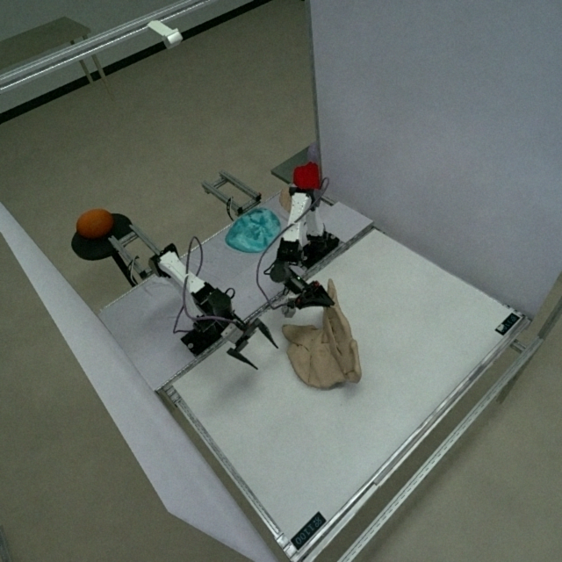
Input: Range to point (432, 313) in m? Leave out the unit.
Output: 1.59
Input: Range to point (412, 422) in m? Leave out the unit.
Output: 1.35
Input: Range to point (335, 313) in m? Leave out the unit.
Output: 1.42
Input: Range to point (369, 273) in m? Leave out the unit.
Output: 1.76
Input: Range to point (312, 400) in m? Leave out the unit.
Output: 1.44
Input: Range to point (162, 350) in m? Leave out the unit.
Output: 1.65
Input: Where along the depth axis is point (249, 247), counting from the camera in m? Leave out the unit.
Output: 1.92
